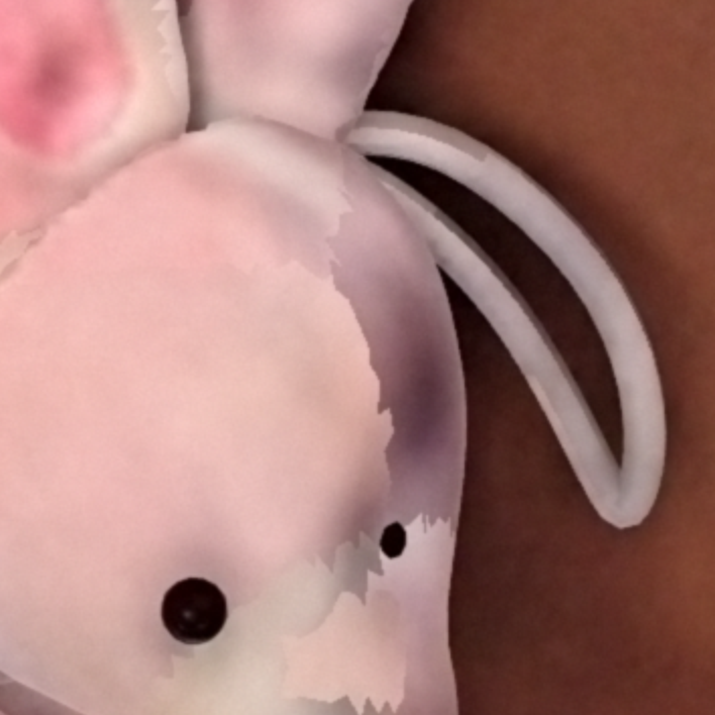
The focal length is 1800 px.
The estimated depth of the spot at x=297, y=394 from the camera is 8 cm.
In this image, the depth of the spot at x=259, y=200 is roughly 9 cm.
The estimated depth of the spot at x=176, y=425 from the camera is 8 cm.
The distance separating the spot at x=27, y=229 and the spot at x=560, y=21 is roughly 4 cm.
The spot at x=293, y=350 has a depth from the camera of 8 cm.
